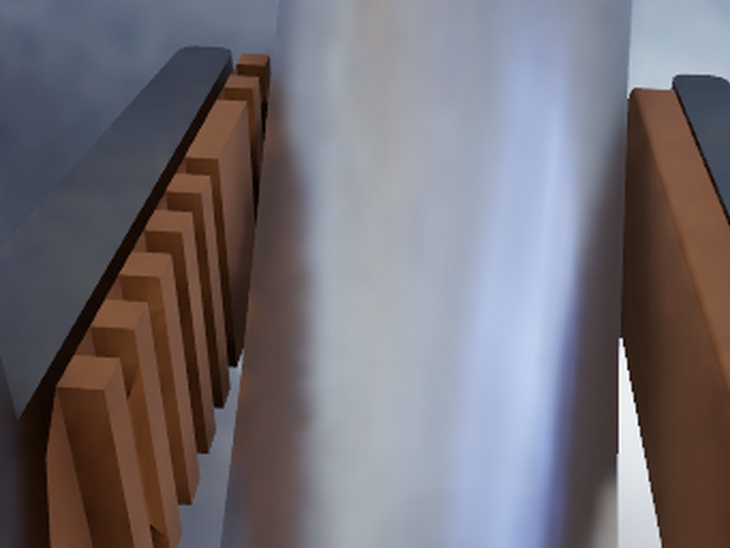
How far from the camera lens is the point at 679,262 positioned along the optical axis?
0.051 metres

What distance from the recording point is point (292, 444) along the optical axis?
0.053 meters

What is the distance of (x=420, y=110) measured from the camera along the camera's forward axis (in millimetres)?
60

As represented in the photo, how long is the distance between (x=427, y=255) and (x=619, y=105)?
18 mm

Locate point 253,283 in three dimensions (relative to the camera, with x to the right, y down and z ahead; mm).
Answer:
(-7, 1, 60)

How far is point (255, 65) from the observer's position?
6.7 centimetres

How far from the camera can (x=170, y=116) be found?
0.061 metres

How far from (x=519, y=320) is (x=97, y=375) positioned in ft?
0.079

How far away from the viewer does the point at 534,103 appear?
6.0 cm

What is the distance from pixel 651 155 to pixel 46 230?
0.119 feet

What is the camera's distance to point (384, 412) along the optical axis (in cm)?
5.2

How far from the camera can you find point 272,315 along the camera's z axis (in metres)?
0.057

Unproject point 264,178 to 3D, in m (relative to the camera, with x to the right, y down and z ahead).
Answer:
(-0.007, -0.006, 0.063)

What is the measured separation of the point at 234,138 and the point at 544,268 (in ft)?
0.068

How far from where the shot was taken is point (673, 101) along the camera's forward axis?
0.065 meters

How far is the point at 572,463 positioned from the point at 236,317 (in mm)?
24

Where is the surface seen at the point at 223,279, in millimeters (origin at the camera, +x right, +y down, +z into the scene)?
(-9, 0, 61)
